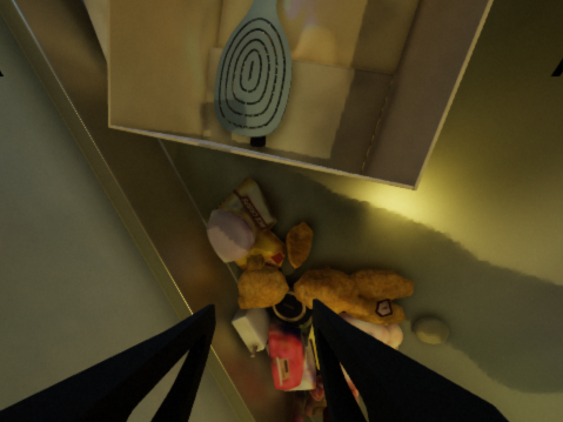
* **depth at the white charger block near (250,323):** 25.8 cm
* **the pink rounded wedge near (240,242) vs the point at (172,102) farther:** The pink rounded wedge near (240,242)
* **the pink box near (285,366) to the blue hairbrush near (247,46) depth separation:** 7.8 cm
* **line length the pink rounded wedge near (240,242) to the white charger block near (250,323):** 11.3 cm
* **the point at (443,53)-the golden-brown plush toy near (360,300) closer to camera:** The point at (443,53)
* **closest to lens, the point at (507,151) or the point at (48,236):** The point at (48,236)
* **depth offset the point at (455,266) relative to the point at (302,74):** 5.1 cm
